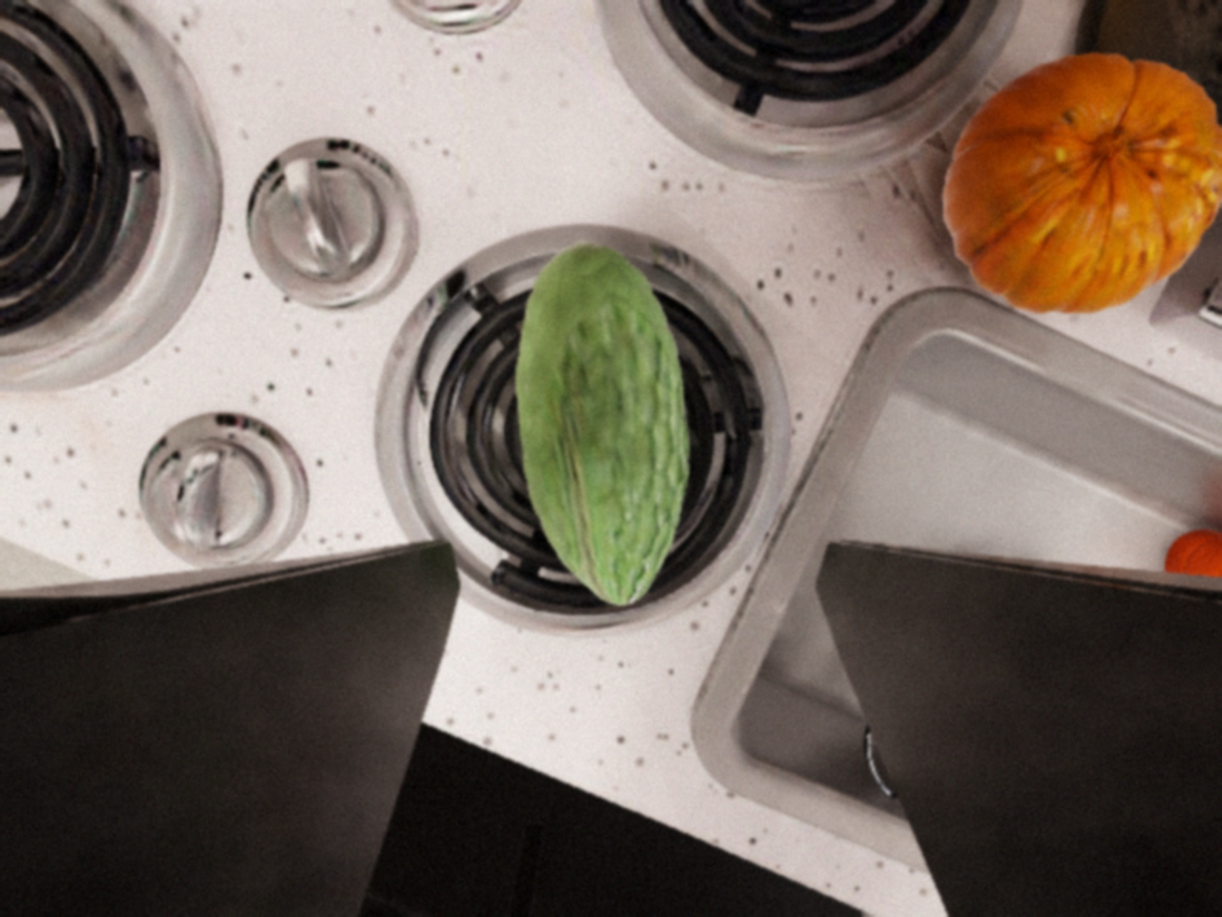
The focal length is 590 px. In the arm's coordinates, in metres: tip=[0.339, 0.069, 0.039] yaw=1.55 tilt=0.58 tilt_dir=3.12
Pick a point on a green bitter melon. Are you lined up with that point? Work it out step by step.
Green bitter melon: pixel (590, 486)
Where the gripper would land: (631, 520)
Gap right in the image ≈ -0.009 m
Gap up in the image ≈ 0.009 m
Image right, in the arm's axes = (cos(yaw), sin(yaw)) = (cos(1.55), sin(1.55)) = (0.021, 1.000)
Image up, in the arm's axes = (-sin(yaw), cos(yaw)) = (-1.000, 0.021)
Move = gap right · image right + gap up · image up = -0.009 · (0.021, 1.000) + 0.009 · (-1.000, 0.021) = (-0.009, -0.009) m
Target = tip + move = (0.339, 0.069) + (-0.009, -0.009) = (0.330, 0.060) m
Length of the move = √((-0.009)² + (-0.009)²) = 0.013 m
Lined up (within 0.02 m)? 0.013 < 0.02, so yes
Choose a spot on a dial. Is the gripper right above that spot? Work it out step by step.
Dial: pixel (224, 505)
Where the gripper would land: (631, 520)
Gap right in the image ≈ -0.125 m
Gap up in the image ≈ -0.004 m
Image right, in the arm's axes = (cos(yaw), sin(yaw)) = (cos(1.55), sin(1.55)) = (0.021, 1.000)
Image up, in the arm's axes = (-sin(yaw), cos(yaw)) = (-1.000, 0.021)
Move = gap right · image right + gap up · image up = -0.125 · (0.021, 1.000) + (-0.004) · (-1.000, 0.021) = (0.001, -0.125) m
Target = tip + move = (0.339, 0.069) + (0.001, -0.125) = (0.340, -0.056) m
Length of the move = √(0.001² + (-0.125)²) = 0.125 m
Lined up (within 0.02 m)? 0.125 ≥ 0.02, so no
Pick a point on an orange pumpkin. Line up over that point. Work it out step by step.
Orange pumpkin: pixel (1089, 172)
Where the gripper would land: (631, 520)
Gap right in the image ≈ 0.112 m
Gap up in the image ≈ 0.083 m
Image right, in the arm's axes = (cos(yaw), sin(yaw)) = (cos(1.55), sin(1.55)) = (0.021, 1.000)
Image up, in the arm's axes = (-sin(yaw), cos(yaw)) = (-1.000, 0.021)
Move = gap right · image right + gap up · image up = 0.112 · (0.021, 1.000) + 0.083 · (-1.000, 0.021) = (-0.081, 0.114) m
Target = tip + move = (0.339, 0.069) + (-0.081, 0.114) = (0.258, 0.183) m
Length of the move = √((-0.081)² + 0.114²) = 0.140 m
Lined up before moving (within 0.02 m)? 0.140 ≥ 0.02, so no
